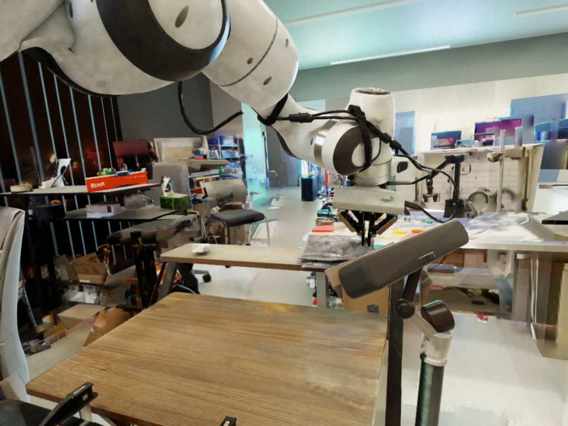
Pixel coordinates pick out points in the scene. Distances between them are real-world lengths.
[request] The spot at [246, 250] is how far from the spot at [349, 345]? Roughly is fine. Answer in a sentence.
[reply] From the spot at [349, 345] to the spot at [246, 250] it is 0.40 metres.
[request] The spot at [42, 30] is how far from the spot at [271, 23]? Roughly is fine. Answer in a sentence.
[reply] From the spot at [271, 23] to the spot at [42, 30] it is 0.23 metres.
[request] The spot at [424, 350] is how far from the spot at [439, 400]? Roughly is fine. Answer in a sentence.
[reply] From the spot at [439, 400] to the spot at [424, 350] it is 0.05 metres.
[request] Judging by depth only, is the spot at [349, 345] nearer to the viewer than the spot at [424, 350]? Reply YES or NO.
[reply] NO
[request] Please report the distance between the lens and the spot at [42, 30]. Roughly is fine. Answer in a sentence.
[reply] The distance between the camera and the spot at [42, 30] comes out to 0.27 metres.
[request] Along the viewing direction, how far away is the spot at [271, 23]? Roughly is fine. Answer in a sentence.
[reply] The spot at [271, 23] has a depth from the camera of 0.40 metres.
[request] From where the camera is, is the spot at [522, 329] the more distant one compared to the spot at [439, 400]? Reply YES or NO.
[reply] YES
